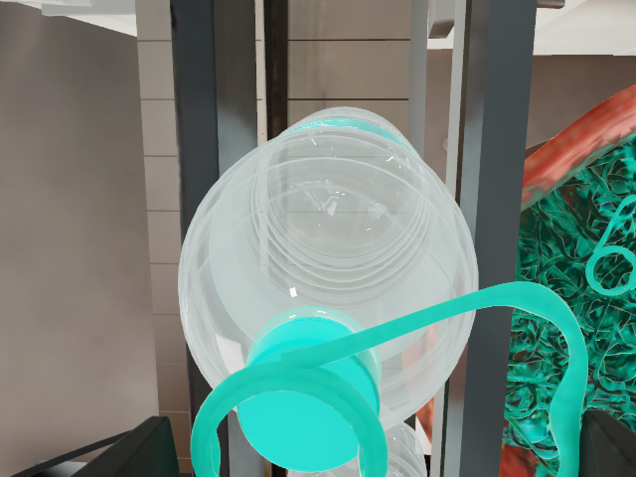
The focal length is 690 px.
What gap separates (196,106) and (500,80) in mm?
132

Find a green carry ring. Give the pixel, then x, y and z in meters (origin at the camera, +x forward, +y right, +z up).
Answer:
(590, 279), at (0.443, 0.176, -0.027)

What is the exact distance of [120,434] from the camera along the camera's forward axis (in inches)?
25.66

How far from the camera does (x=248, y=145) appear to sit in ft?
1.290

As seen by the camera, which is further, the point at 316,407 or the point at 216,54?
the point at 216,54

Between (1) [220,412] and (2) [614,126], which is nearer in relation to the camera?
(1) [220,412]

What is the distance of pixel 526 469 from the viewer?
21.29 inches

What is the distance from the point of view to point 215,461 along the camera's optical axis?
0.374 feet

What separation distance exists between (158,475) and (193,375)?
229 millimetres

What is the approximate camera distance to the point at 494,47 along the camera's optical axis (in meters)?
0.289

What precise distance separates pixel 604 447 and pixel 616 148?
40.6 centimetres

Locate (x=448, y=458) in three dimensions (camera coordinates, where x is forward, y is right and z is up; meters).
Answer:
(0.368, 0.070, -0.118)

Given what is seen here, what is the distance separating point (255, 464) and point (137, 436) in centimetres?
34.6

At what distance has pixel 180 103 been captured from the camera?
1.000 ft

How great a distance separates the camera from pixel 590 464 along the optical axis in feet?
0.335

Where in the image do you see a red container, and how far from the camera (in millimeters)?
[611,109], 402 millimeters

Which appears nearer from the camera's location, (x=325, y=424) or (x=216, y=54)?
(x=325, y=424)

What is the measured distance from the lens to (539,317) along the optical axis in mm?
485

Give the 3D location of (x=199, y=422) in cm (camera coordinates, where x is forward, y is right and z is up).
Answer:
(11.3, -1.9, -3.0)
